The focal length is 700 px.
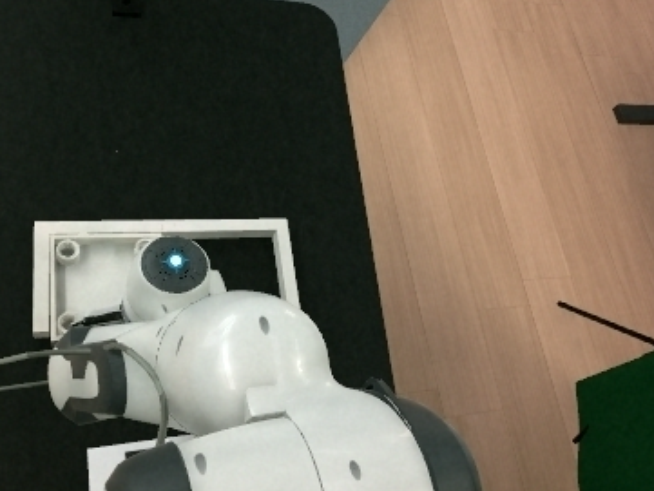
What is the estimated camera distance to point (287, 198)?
1215 mm

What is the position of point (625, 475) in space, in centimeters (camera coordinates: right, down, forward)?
(78.7, 60.6, 183.0)

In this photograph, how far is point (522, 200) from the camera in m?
2.36

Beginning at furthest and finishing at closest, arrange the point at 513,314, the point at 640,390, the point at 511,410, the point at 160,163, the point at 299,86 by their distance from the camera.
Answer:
the point at 513,314 > the point at 511,410 > the point at 640,390 > the point at 299,86 > the point at 160,163

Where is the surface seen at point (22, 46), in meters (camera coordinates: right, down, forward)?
(-0.512, -0.336, 1.171)

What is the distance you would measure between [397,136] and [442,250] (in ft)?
1.37

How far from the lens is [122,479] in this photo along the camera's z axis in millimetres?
349

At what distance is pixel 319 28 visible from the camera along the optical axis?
1394 mm

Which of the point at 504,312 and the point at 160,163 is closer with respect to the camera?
the point at 160,163

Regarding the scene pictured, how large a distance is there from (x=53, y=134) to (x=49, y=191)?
0.335ft

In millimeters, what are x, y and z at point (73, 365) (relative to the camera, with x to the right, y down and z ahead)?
(-232, 109, 638)

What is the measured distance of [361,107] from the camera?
2296 mm

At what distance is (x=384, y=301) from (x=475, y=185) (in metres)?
0.56

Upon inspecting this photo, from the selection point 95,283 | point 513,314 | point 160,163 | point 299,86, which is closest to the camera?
point 95,283

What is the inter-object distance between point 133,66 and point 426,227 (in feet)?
3.92

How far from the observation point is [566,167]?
2.48m

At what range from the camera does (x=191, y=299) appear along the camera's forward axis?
71.6 cm

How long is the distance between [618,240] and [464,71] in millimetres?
807

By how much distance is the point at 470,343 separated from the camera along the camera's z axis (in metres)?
2.07

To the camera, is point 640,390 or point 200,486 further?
point 640,390

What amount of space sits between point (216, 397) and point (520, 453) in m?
1.76

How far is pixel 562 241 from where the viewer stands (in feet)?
7.67
